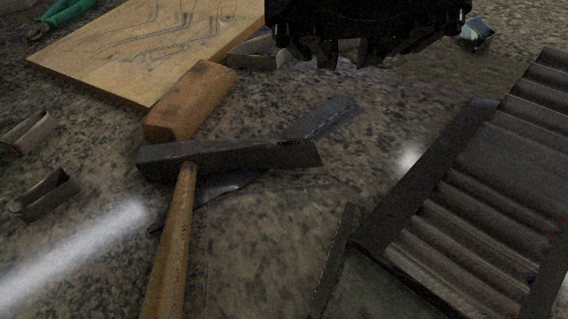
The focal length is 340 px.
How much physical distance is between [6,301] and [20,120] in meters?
0.25

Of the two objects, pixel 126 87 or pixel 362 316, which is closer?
pixel 362 316

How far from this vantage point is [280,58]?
1.466 feet

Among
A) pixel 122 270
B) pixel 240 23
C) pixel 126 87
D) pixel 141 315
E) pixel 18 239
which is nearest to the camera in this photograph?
pixel 141 315

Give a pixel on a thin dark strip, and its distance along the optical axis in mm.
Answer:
[316, 306], 241 mm

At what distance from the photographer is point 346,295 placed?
0.25 metres

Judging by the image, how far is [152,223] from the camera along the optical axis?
0.31 metres

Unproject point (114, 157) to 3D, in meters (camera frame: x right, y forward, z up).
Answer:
(-0.182, 0.369, 0.002)

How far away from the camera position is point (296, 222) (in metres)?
0.29

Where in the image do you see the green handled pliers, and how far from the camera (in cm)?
(62, 7), 63.9 cm

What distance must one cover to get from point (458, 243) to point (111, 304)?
248 mm

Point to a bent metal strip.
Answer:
(37,201)

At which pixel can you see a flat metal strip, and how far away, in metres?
(209, 193), 0.317 metres

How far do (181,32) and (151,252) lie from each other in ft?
1.15

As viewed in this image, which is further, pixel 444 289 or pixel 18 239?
pixel 18 239

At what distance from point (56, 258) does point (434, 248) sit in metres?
0.30

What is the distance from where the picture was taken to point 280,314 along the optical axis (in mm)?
244

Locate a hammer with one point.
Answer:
[167, 301]

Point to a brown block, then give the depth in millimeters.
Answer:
(192, 112), 366 millimeters

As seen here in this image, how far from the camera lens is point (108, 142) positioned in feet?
1.27

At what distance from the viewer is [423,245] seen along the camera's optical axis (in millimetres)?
189

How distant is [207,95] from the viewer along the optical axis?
384 millimetres

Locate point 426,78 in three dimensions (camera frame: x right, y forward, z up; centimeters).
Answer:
(16.8, 40.3, 9.6)
